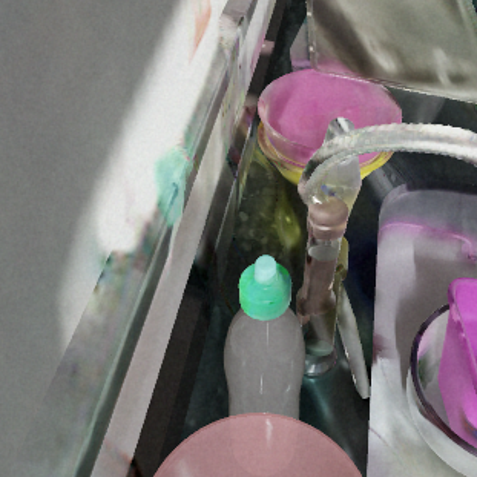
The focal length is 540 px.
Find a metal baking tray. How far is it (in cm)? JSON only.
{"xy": [421, 20], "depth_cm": 85.5}
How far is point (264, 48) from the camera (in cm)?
91.5
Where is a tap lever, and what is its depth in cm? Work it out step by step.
Location: (356, 355)
Edge pixels: (338, 292), (365, 398)
Apparent size = √((365 - 338)² + (398 - 292)²) = 109 px
True size ≈ 9.9 cm
Distance from the camera = focal length · true size / apparent size = 540 · 9.9 / 109 = 49.0 cm
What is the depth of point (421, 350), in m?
0.701
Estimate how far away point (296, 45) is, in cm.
78.8
